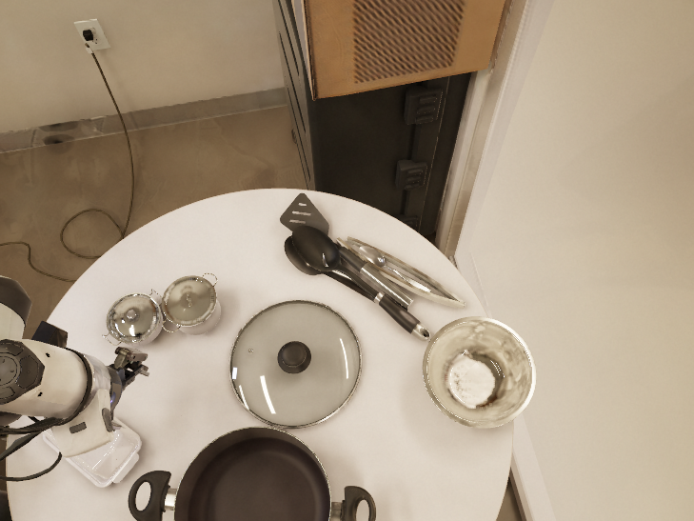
Operator: How far from the camera would you say the black cooking spoon @ 306,243 is? In cm, please. A rough figure will do. Don't use digits.
Robot: one hundred thirty-two centimetres
Operator: Tell me how far into the scene the steel bowl @ 477,365 sits, measured from the camera. In cm, please. A rough figure will do. Don't use digits.
Robot: one hundred twenty-three centimetres
Operator: Estimate, in the real 3D scene, the distance from the glass lid @ 310,374 to the large black pot @ 241,472. In cm, please. A rough figure will do. Don't use digits.
Robot: twenty centimetres
Operator: What's the distance to the metal utensil @ 424,277 from the camera position? In cm, please. A rough figure will do. Don't use digits.
Robot: one hundred thirty centimetres
Operator: What depth would a depth sensor at the camera report for the slotted turner @ 389,289? In cm, please. A rough figure will do. Don't use digits.
Robot: one hundred twenty-seven centimetres
